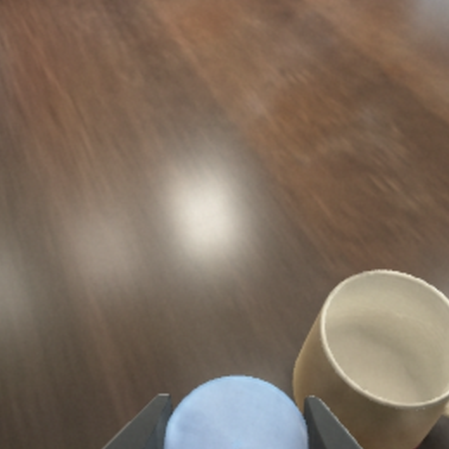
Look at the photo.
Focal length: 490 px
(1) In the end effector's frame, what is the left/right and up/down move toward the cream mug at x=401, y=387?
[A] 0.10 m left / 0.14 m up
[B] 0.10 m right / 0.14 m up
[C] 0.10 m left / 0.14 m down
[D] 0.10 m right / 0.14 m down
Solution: D
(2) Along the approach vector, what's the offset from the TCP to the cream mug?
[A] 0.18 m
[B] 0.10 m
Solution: A
